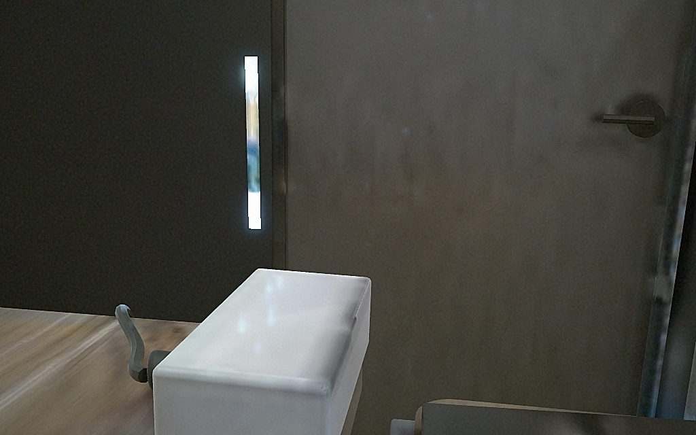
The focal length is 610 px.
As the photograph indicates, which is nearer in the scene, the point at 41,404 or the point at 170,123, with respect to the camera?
the point at 41,404

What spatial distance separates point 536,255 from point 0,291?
4.886 feet

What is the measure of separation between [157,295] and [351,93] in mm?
764

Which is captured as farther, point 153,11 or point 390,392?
point 390,392

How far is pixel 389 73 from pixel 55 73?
86.5cm

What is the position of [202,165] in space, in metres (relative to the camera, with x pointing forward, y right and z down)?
(1.577, -0.376, -0.135)

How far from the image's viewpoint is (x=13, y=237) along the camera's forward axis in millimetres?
1698

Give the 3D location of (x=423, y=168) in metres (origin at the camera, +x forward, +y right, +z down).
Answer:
(1.522, 0.188, -0.123)

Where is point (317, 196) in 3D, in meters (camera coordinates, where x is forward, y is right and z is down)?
(1.575, -0.080, -0.055)

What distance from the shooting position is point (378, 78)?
1490 mm

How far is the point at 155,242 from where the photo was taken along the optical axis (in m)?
1.642

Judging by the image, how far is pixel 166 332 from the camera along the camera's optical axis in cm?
39.1

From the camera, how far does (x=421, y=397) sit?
165.6 centimetres

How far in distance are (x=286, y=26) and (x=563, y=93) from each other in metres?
0.685

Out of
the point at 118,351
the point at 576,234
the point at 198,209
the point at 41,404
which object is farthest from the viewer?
the point at 198,209

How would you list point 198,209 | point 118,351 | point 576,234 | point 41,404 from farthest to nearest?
point 198,209 > point 576,234 > point 118,351 > point 41,404

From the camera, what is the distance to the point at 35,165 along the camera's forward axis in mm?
1642

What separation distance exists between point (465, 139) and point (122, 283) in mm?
1004

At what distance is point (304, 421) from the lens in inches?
9.18

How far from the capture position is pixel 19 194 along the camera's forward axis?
1667mm

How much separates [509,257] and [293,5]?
822 mm

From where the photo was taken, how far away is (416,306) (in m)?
1.602

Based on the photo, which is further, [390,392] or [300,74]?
[390,392]
